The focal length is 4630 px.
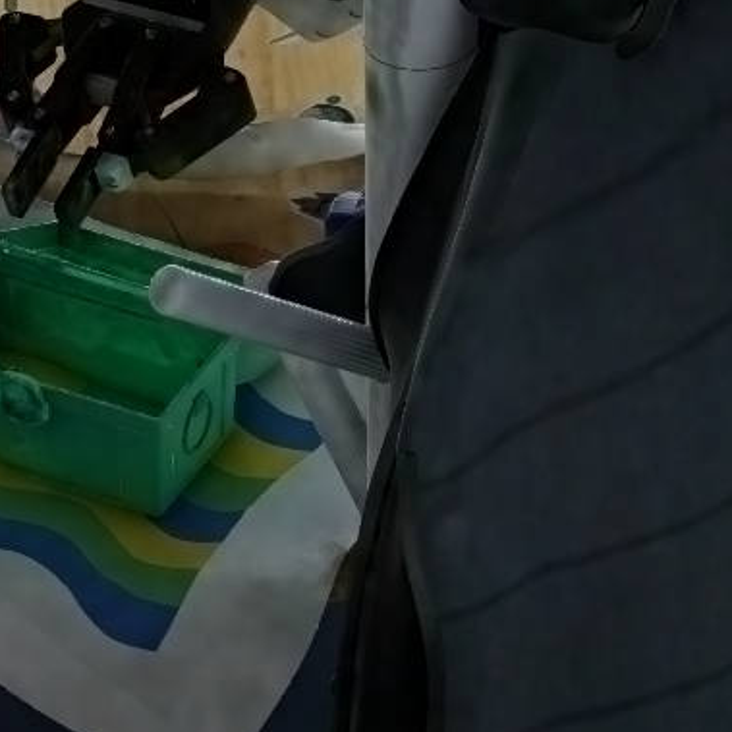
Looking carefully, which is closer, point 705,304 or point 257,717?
point 705,304

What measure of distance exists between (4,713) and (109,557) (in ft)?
2.430

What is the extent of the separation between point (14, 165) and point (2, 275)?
162mm

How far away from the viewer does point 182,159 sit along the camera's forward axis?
2142mm

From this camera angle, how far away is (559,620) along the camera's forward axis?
152.2 centimetres

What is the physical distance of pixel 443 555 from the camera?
1.473m

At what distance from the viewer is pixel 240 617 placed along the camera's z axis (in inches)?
77.41

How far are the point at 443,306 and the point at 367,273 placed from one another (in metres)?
0.144

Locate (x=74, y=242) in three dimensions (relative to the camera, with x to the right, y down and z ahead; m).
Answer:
(-0.135, -0.057, 2.146)

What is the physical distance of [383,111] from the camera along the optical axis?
5.062 feet

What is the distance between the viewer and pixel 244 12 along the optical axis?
2.187 meters

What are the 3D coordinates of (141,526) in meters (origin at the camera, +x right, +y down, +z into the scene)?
(-0.097, 0.070, 2.015)

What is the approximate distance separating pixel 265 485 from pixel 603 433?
0.546 meters

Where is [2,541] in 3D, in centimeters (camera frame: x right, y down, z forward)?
(-15.8, 7.6, 200.9)

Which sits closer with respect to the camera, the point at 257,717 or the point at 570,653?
the point at 570,653

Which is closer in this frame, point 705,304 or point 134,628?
point 705,304

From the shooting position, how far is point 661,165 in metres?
1.491

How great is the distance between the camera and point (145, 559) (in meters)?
1.995

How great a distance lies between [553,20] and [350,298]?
0.200m

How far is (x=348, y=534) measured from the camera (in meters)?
1.991

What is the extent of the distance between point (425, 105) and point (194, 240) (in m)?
0.664
